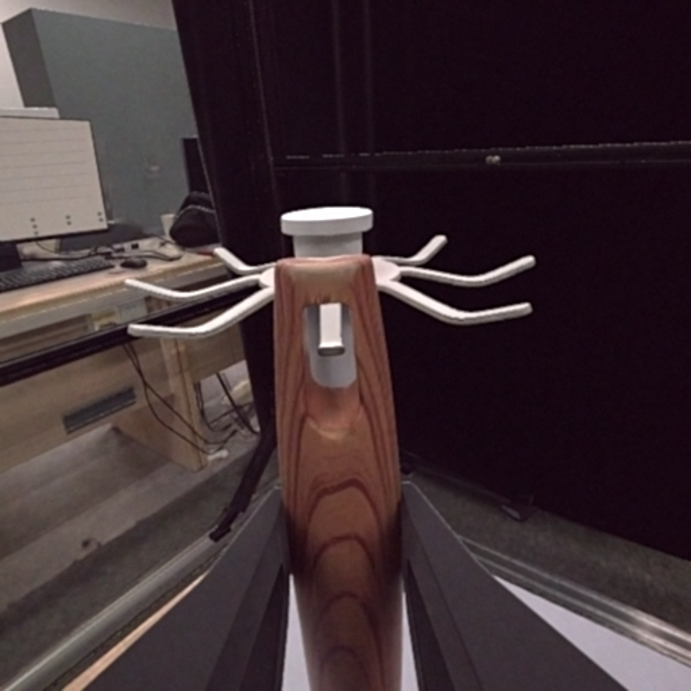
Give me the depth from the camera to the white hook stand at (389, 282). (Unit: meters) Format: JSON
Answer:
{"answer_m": 0.13}
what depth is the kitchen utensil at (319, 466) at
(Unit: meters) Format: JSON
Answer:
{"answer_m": 0.09}
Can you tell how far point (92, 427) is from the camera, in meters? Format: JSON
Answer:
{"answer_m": 1.44}
